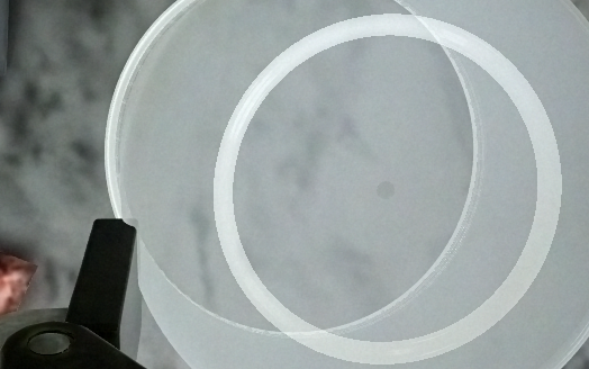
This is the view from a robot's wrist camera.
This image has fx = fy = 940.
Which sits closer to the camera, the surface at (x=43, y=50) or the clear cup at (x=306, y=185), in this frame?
clear cup at (x=306, y=185)

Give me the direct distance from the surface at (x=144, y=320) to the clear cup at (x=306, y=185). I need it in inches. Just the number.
5.9

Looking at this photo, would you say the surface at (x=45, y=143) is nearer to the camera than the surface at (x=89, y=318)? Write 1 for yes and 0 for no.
0

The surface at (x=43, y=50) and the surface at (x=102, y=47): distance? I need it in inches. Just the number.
0.7

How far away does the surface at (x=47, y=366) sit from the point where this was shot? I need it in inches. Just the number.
4.1

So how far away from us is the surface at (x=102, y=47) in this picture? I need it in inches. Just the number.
11.0

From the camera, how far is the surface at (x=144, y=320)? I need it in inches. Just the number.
11.4

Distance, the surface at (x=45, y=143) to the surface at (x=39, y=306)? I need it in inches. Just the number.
2.0

